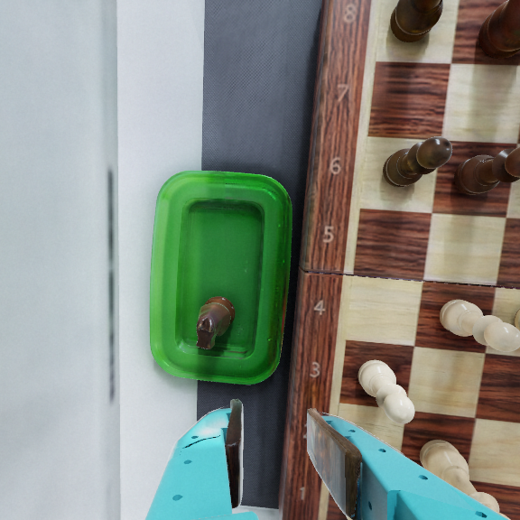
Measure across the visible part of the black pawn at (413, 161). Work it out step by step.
True size ≈ 2.8 cm
Edges: (385, 179), (448, 140)
Apparent size = √((448 - 385)² + (179 - 140)²) = 74 px
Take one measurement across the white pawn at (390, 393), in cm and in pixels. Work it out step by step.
True size ≈ 2.9 cm
Edges: (364, 363), (412, 419)
Apparent size = √((412 - 364)² + (419 - 363)²) = 74 px
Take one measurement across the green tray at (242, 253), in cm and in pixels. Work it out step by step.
True size ≈ 11.4 cm
Edges: (211, 381), (227, 171)
Apparent size = √((227 - 211)² + (381 - 171)²) = 211 px
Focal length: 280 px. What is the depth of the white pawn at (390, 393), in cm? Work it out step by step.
Depth = focal length · true size / apparent size = 280 · 2.9 / 74 = 11.0 cm
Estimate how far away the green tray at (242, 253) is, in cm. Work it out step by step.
Depth = focal length · true size / apparent size = 280 · 11.4 / 211 = 15.1 cm
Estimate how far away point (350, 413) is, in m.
0.13
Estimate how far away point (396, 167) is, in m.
0.11
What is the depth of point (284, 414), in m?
0.16
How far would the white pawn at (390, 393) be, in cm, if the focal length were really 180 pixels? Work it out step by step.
Depth = focal length · true size / apparent size = 180 · 2.9 / 74 = 7.1 cm
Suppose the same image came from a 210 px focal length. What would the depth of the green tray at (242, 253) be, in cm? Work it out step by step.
Depth = focal length · true size / apparent size = 210 · 11.4 / 211 = 11.3 cm
